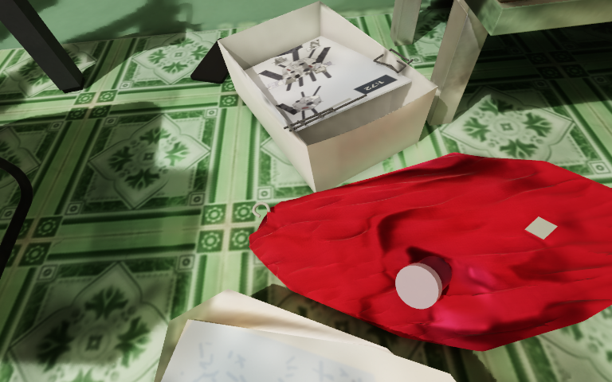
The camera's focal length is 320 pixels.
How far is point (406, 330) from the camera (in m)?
0.370
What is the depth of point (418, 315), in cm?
38.0
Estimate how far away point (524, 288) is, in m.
0.377
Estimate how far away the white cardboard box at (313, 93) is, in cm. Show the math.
Actual size ≈ 23.8 cm
Opposite edges: (266, 131), (379, 43)
Size in pixels = √((379 − 266)² + (131 − 43)²) = 143 px
Depth = focal length × actual size / size in pixels = 320 × 23.8 / 143 = 53.3 cm
